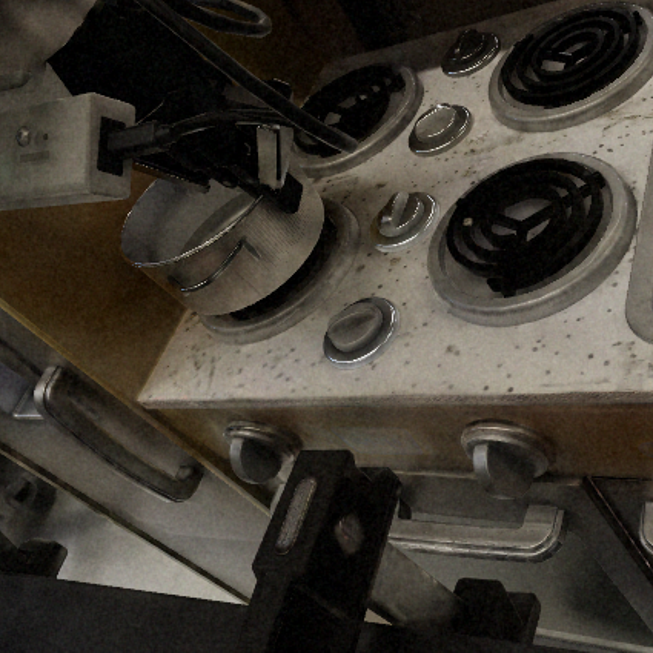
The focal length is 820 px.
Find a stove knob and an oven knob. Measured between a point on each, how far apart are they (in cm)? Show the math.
Stove knob: pixel (341, 326), depth ≈ 50.6 cm
Oven knob: pixel (490, 457), depth ≈ 46.0 cm
Offset across the image ≈ 11.4 cm
Depth offset = 50.6 − 46.0 = 4.6 cm
Total distance = √(offset across the image² + depth offset²) = √(11.4² + 4.6²) = 12.3 cm
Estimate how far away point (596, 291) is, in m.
0.454
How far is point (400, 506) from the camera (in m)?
0.586
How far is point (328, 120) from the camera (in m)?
0.710
